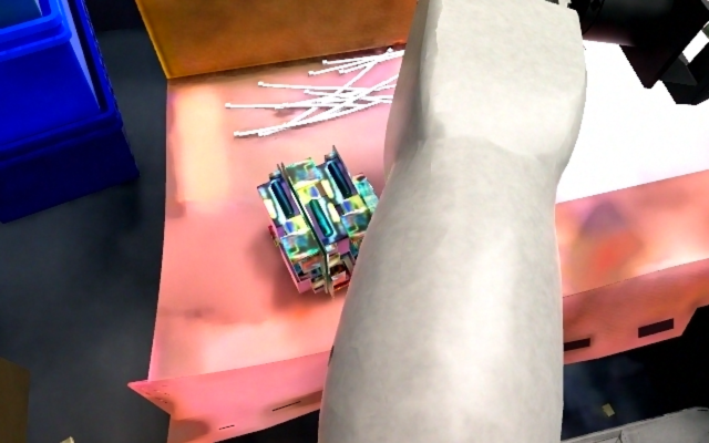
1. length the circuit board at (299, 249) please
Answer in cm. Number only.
8
